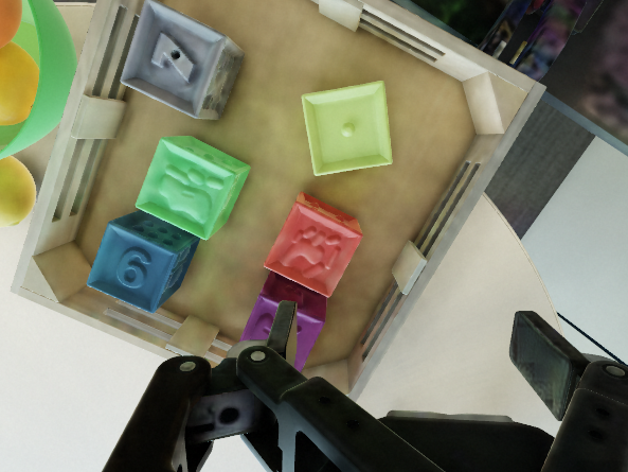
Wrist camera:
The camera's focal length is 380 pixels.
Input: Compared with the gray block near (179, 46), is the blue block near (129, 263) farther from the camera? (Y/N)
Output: Y
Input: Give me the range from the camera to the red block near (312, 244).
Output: The red block near (312, 244) lies at roughly 272 millimeters from the camera.
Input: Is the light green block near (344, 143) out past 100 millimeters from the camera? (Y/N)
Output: Y
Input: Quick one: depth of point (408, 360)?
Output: From where the picture was taken, point (408, 360) is about 359 millimeters away.
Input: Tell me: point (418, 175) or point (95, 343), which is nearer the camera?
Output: Of point (418, 175) and point (95, 343), the shallower in depth is point (418, 175).
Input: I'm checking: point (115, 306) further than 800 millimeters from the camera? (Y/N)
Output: N
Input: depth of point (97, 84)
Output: The range from the camera to point (97, 84) is 274 millimeters.
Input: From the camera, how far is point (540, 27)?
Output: Point (540, 27) appears at a camera distance of 282 millimeters.
